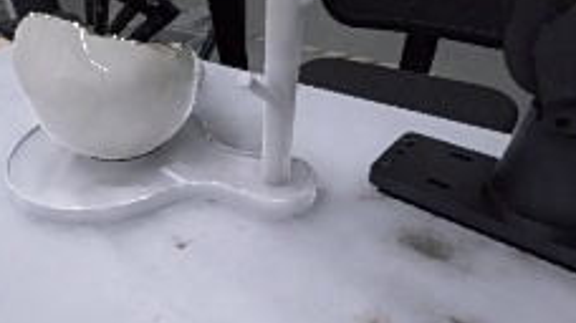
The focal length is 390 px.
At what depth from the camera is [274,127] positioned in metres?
0.26

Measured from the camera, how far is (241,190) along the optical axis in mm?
271

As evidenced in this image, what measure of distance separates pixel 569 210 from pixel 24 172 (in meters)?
0.36

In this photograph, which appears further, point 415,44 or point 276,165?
point 415,44

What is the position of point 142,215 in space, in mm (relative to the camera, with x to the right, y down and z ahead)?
(-108, 40, 262)

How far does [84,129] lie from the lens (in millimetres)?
248

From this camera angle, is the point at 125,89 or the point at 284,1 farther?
the point at 125,89

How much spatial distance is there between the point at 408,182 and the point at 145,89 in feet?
0.61

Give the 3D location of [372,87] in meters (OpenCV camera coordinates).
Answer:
(0.156, -0.146, 0.923)

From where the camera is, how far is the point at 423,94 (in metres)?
0.90

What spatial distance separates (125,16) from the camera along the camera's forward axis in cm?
35.9

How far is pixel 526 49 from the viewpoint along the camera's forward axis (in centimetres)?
22.2

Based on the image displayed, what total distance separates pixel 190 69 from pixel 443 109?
0.66 meters

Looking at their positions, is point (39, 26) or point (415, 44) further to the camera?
point (415, 44)

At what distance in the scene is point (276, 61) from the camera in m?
0.23

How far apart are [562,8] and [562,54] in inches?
0.72

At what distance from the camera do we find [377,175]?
0.29 meters
